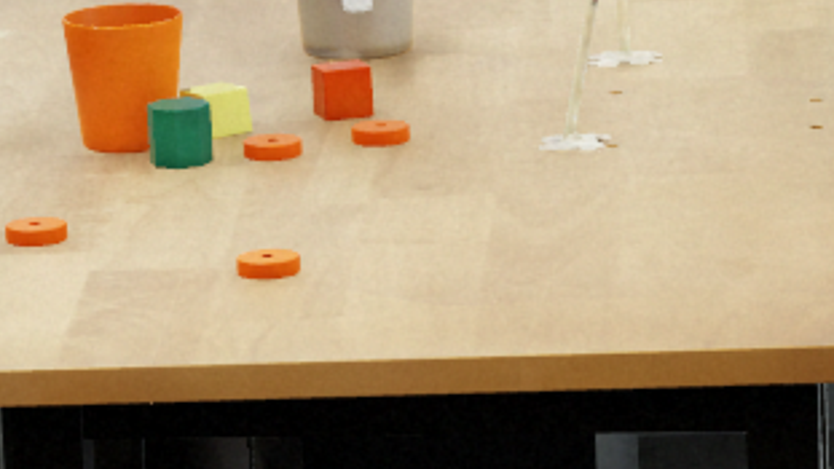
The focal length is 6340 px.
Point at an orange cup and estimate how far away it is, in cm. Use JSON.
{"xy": [111, 44], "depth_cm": 396.9}
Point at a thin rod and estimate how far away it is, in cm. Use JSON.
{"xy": [577, 143], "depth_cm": 394.1}
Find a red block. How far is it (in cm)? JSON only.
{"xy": [339, 89], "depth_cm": 405.4}
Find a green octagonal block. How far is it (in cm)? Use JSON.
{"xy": [175, 121], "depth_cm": 393.4}
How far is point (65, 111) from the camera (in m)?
4.131
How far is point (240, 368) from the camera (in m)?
3.454
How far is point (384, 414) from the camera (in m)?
3.524
